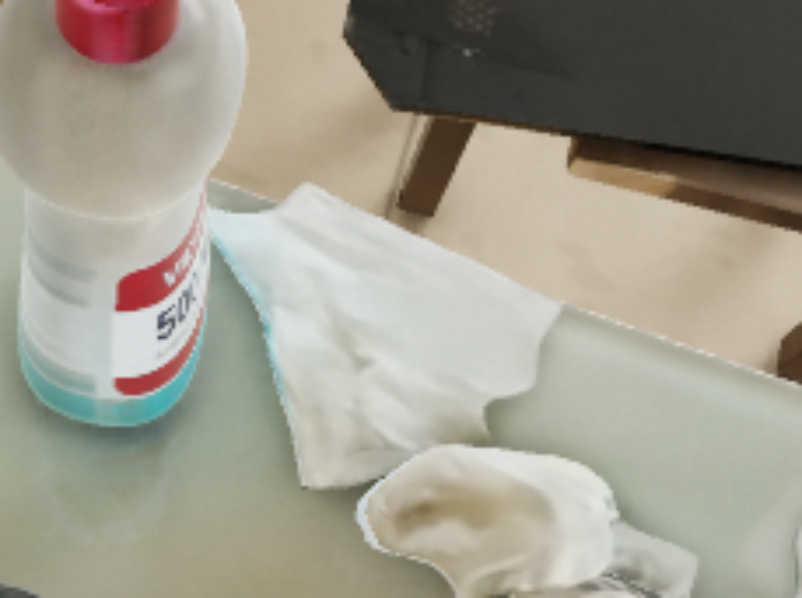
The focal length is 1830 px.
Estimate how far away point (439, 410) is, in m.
0.592
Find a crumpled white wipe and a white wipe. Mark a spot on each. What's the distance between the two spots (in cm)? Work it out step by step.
Crumpled white wipe: at (523, 508), depth ≈ 56.0 cm
White wipe: at (386, 323), depth ≈ 59.9 cm
Difference across the image ≈ 6.9 cm
Depth difference = 59.9 - 56.0 = 3.9 cm
Distance = √(difference across the image² + depth difference²) = √(6.9² + 3.9²) = 7.9 cm
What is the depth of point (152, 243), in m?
0.453
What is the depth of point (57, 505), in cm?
57.5
